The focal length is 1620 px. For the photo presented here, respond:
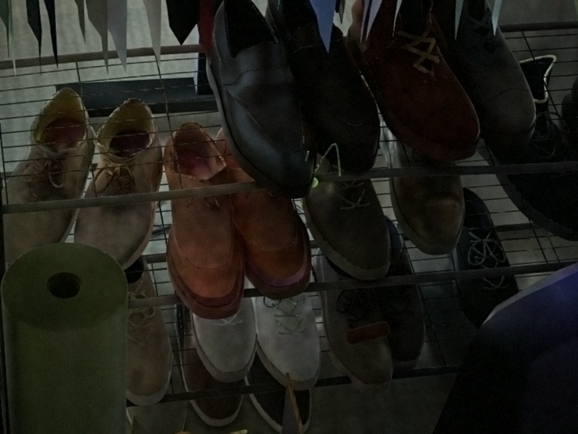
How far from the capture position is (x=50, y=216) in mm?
2176

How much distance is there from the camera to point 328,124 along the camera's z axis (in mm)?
2068

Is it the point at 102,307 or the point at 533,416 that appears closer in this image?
the point at 102,307

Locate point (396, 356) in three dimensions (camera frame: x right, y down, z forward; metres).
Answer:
(0.159, 0.204, 2.374)

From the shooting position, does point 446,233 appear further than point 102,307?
Yes

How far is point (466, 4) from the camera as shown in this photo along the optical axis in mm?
2146

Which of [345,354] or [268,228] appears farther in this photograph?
[345,354]

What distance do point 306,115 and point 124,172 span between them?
293 mm

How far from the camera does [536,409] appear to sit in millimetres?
2094

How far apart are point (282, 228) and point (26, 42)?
40.67 inches

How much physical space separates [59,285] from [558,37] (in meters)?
0.991

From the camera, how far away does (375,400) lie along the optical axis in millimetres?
2493

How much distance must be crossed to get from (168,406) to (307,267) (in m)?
0.358

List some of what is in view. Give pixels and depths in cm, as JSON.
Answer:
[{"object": "rolled mat", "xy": [85, 313], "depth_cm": 177.0}, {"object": "shoe rack", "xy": [99, 56], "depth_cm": 220.7}, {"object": "reddish-brown shoe", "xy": [208, 254], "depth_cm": 215.9}]

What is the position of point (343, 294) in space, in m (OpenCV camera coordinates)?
(0.081, 0.115, 2.402)

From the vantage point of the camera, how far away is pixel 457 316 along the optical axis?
2.630 meters

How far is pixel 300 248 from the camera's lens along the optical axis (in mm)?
2217

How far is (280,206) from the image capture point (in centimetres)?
222.7
